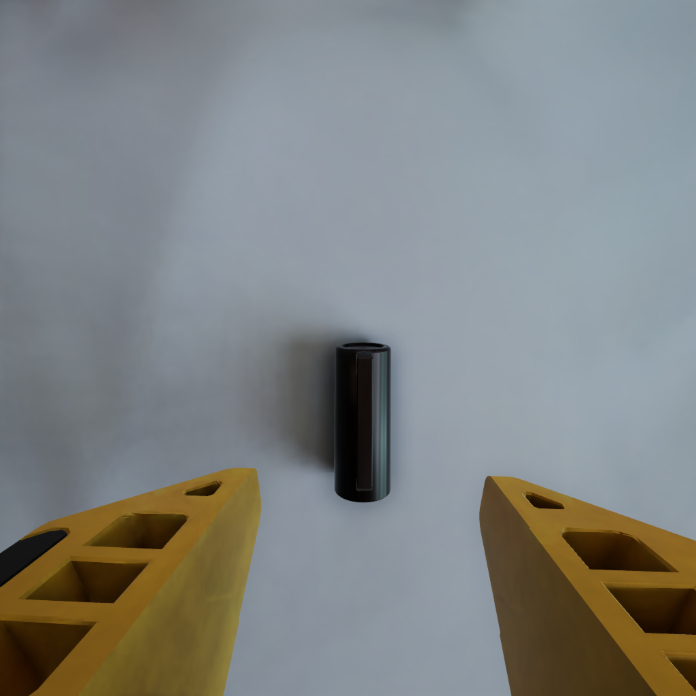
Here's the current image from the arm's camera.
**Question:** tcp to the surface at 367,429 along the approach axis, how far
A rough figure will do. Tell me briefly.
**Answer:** 0.03 m or so.

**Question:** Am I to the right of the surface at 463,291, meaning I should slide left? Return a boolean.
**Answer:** False

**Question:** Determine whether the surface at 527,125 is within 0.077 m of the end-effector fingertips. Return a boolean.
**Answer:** False

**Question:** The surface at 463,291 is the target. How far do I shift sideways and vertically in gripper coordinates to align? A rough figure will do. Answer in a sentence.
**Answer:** It's 0.03 m to the right and 0.02 m up.

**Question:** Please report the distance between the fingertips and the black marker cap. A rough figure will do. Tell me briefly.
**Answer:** approx 0.03 m

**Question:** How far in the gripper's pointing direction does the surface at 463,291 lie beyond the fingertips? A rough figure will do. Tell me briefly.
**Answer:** About 0.06 m along the axis.

